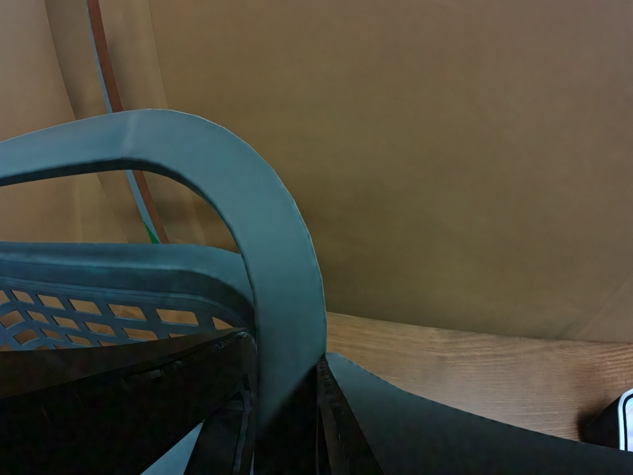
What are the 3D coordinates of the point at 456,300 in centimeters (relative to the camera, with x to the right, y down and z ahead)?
(17.3, 7.8, 37.3)

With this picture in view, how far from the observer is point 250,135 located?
28.4 cm

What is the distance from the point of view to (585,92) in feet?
0.582

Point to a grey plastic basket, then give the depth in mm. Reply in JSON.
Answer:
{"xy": [227, 286], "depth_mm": 140}

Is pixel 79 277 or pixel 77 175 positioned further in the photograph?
pixel 77 175

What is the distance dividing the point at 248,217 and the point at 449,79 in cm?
20.9

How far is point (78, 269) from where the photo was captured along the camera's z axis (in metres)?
0.148

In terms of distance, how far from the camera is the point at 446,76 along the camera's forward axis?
20.8 centimetres

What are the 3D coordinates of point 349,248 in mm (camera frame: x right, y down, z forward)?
(36, 12, 353)

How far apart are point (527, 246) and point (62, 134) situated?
379 millimetres

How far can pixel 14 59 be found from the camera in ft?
0.656

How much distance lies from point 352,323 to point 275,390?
383mm

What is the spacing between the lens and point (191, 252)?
15.2 cm

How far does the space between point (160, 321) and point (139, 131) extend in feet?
0.392

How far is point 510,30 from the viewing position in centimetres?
16.9

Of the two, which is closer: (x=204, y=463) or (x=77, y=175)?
(x=204, y=463)

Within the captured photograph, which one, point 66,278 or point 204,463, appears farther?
point 66,278

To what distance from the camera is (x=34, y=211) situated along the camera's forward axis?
281 millimetres
